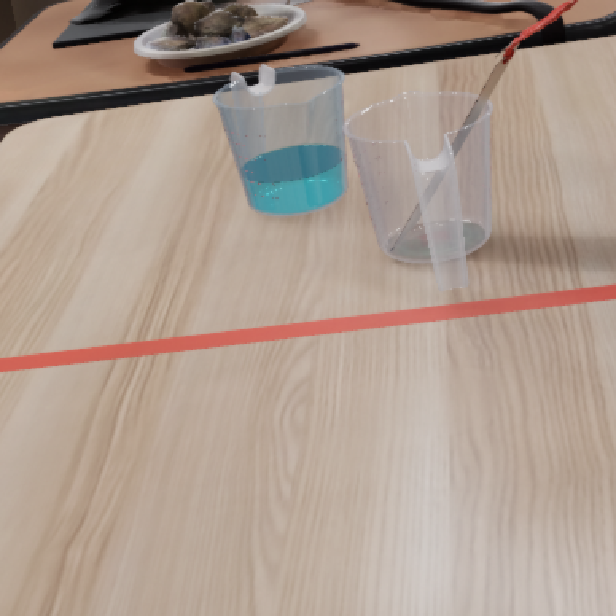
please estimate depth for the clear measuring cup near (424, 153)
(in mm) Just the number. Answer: 980
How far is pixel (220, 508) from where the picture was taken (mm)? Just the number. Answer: 716
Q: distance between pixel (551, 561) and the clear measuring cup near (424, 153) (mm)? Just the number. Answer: 405
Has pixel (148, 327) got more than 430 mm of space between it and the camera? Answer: yes
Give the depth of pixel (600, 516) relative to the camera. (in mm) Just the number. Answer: 657
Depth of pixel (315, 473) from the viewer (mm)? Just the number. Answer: 730
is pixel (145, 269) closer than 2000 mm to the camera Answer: yes
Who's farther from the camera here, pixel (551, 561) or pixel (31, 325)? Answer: pixel (31, 325)
